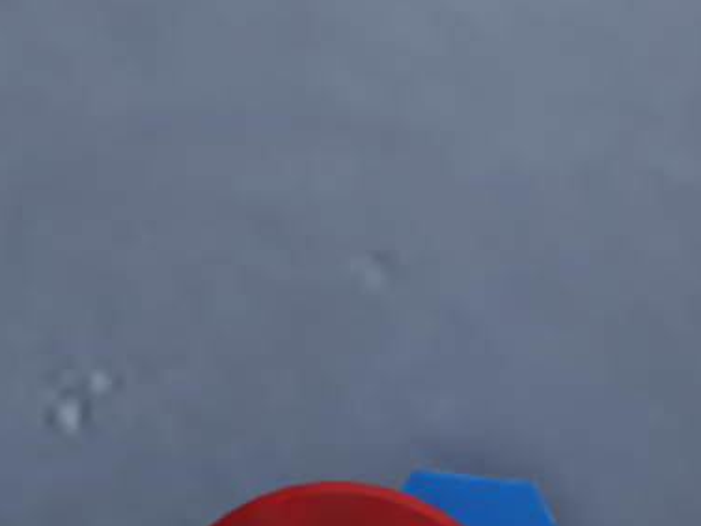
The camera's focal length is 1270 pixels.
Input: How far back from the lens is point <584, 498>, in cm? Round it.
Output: 20
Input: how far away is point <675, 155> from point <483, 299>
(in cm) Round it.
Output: 4
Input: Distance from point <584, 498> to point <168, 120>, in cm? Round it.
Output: 10
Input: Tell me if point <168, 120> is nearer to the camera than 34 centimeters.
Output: yes
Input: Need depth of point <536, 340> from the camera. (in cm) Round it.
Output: 21
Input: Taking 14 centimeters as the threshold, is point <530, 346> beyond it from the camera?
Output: yes
